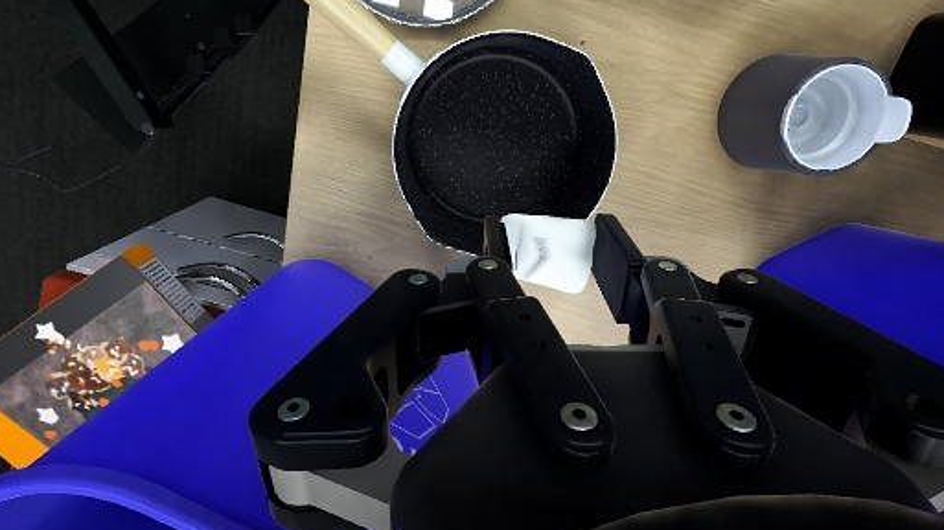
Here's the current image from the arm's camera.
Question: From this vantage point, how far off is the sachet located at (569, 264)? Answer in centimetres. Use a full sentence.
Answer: From the viewpoint of this photo, the sachet located at (569, 264) is 16.9 centimetres away.

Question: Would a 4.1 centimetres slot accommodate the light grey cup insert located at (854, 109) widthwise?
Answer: no

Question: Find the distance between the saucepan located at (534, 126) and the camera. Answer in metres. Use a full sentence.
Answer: The z-distance from the camera to the saucepan located at (534, 126) is 0.423 metres.

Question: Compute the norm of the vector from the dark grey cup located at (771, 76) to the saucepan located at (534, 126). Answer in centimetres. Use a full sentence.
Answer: The 3D distance between the dark grey cup located at (771, 76) and the saucepan located at (534, 126) comes to 18.7 centimetres.

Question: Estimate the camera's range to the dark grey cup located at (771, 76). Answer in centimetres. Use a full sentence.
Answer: The depth of the dark grey cup located at (771, 76) is 37.7 centimetres.

